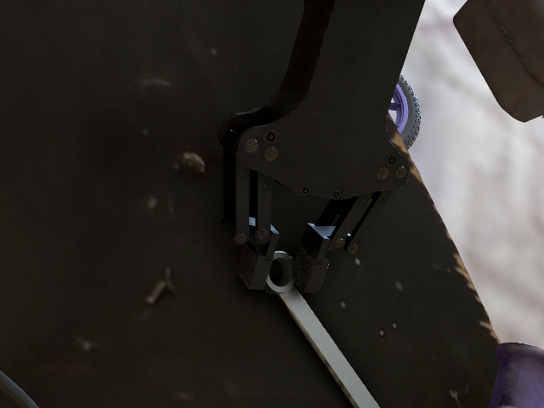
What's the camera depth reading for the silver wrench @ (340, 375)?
11.5 in

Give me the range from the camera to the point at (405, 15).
9.8 in

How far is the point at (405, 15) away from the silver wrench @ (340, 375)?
6.8 in

